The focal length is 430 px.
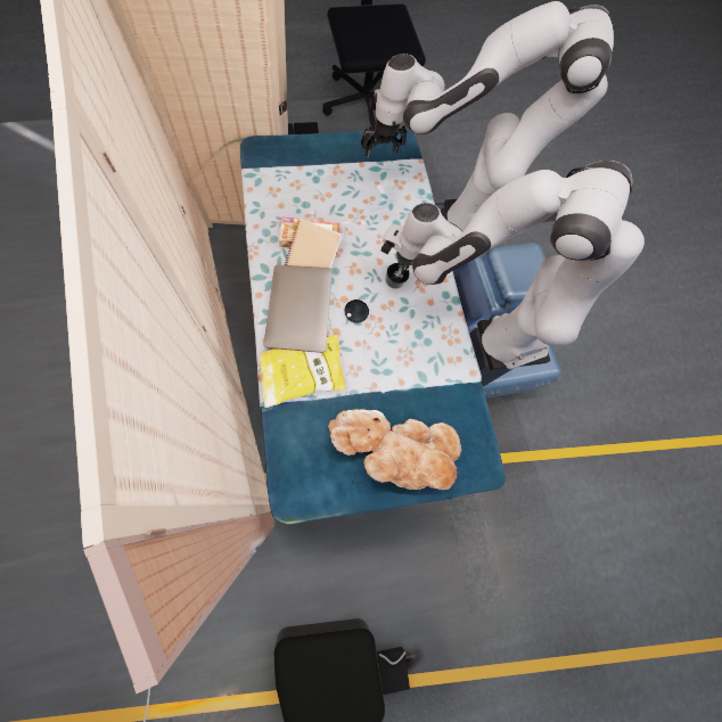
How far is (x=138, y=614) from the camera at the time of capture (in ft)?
1.085

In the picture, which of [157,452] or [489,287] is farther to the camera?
[489,287]

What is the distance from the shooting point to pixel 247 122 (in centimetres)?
162.5

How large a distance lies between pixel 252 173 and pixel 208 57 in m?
0.388

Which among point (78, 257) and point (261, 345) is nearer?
point (78, 257)

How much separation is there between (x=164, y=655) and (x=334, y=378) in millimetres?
1030

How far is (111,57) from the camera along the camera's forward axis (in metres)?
0.797

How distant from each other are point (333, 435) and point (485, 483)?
49.2 cm

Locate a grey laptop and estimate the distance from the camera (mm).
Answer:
(303, 295), 1402 mm

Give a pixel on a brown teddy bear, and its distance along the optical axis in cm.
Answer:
(410, 459), 123.1 cm

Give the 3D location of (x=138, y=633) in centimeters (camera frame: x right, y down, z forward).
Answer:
(-16.3, 19.9, 31.8)

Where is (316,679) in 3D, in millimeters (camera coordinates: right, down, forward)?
(-166, 1137, 1611)

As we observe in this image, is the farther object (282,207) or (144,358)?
(282,207)

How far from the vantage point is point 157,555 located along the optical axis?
430 millimetres

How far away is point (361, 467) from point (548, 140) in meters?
1.071

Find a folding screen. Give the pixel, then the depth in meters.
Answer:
[162, 398], 0.587 meters

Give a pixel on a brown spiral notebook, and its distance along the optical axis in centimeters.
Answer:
(316,251), 144.9 centimeters

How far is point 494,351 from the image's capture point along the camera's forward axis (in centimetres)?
142.3

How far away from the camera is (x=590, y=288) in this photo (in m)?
0.983

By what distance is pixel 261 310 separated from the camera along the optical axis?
1.410m

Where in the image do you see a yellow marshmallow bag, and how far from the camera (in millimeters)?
(305,377), 1333 millimeters

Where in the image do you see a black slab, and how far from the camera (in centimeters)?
(333,678), 161.9 centimeters

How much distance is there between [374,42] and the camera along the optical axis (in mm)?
2253
